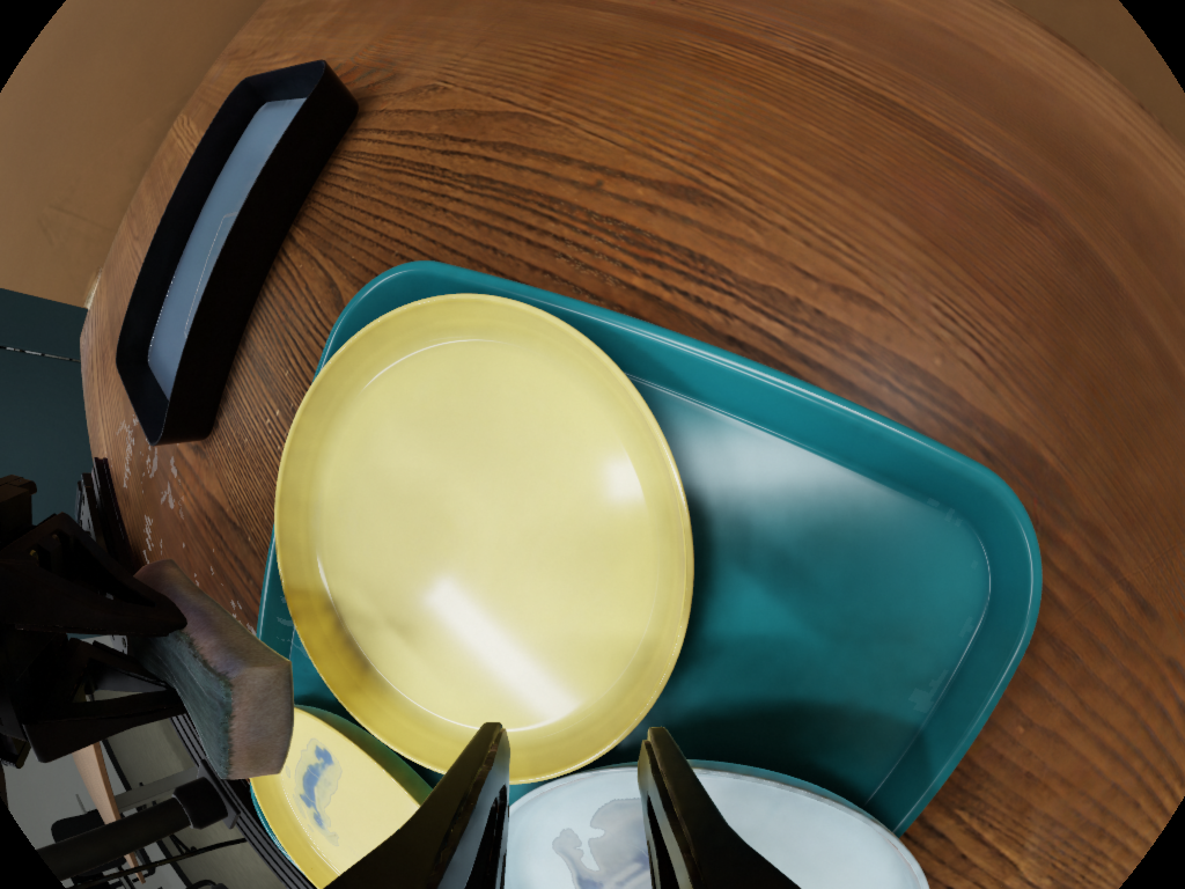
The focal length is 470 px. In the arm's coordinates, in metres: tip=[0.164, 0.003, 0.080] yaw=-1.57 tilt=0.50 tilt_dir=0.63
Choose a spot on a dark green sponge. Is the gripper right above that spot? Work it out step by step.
Dark green sponge: at (240, 697)
Where the gripper would land: (640, 645)
Gap right in the picture ≈ -0.101 m
Gap up in the picture ≈ -0.012 m
Picture right, in the arm's axes = (cos(yaw), sin(yaw)) = (cos(-1.57), sin(-1.57)) = (0.001, -1.000)
Picture up, in the arm's axes = (-sin(yaw), cos(yaw)) = (1.000, 0.001)
Move = gap right * picture right + gap up * picture up = -0.101 * (0.001, -1.000) + (-0.012) * (1.000, 0.001) = (-0.012, 0.101) m
Goal = tip + move = (0.164, 0.003) + (-0.012, 0.101) = (0.152, 0.104) m
Length of the move = sqrt((-0.012)^2 + 0.101^2) = 0.102 m
Lined up (within 0.02 m)? 0.102 >= 0.02, so no
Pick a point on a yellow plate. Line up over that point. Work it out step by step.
Yellow plate: at (431, 592)
Where the gripper would land: (640, 645)
Gap right in the picture ≈ -0.085 m
Gap up in the picture ≈ 0.010 m
Picture right, in the arm's axes = (cos(yaw), sin(yaw)) = (cos(-1.57), sin(-1.57)) = (0.001, -1.000)
Picture up, in the arm's axes = (-sin(yaw), cos(yaw)) = (1.000, 0.001)
Move = gap right * picture right + gap up * picture up = -0.085 * (0.001, -1.000) + 0.010 * (1.000, 0.001) = (0.010, 0.085) m
Goal = tip + move = (0.164, 0.003) + (0.010, 0.085) = (0.174, 0.088) m
Length of the move = sqrt(0.010^2 + 0.085^2) = 0.086 m
Lined up before moving (within 0.02 m)? 0.086 >= 0.02, so no
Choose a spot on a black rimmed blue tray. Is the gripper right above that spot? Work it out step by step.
Black rimmed blue tray: at (204, 250)
Where the gripper would land: (640, 645)
Gap right in the picture ≈ -0.338 m
Gap up in the picture ≈ 0.225 m
Picture right, in the arm's axes = (cos(yaw), sin(yaw)) = (cos(-1.57), sin(-1.57)) = (0.001, -1.000)
Picture up, in the arm's axes = (-sin(yaw), cos(yaw)) = (1.000, 0.001)
Move = gap right * picture right + gap up * picture up = -0.338 * (0.001, -1.000) + 0.225 * (1.000, 0.001) = (0.225, 0.338) m
Goal = tip + move = (0.164, 0.003) + (0.225, 0.338) = (0.389, 0.341) m
Length of the move = sqrt(0.225^2 + 0.338^2) = 0.406 m
Lined up (within 0.02 m)? 0.406 >= 0.02, so no
